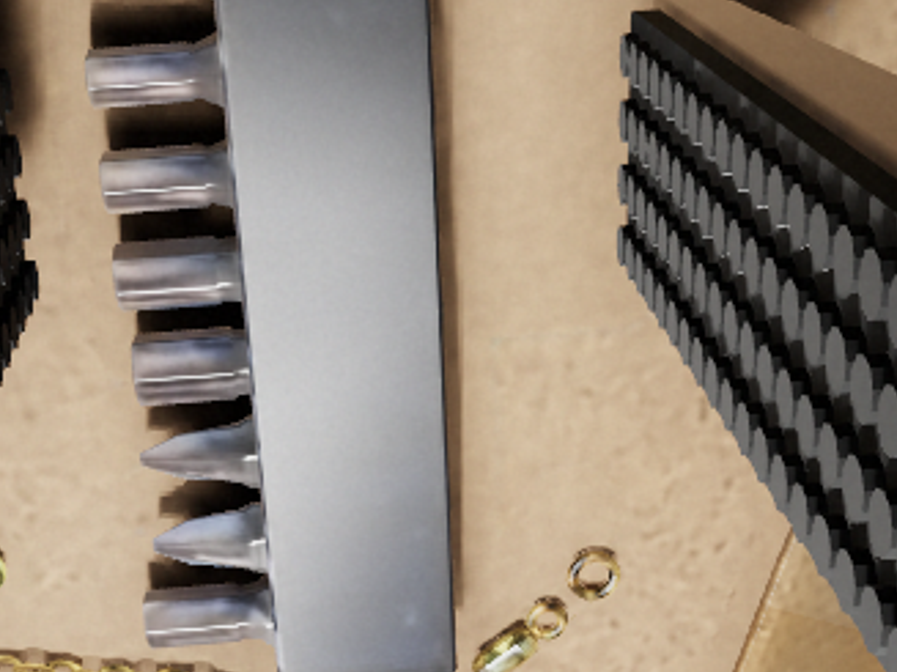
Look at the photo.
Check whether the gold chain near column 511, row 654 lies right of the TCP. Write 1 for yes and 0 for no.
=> 1
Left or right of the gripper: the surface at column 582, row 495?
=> right
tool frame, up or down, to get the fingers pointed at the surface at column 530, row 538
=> down
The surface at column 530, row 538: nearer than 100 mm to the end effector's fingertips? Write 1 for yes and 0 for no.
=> 1
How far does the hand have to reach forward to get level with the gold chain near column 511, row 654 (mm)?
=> 13
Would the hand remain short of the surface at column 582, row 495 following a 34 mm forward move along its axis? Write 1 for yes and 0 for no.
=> 0
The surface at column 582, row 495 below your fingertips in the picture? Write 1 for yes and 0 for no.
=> 1
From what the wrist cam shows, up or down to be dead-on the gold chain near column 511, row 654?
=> down
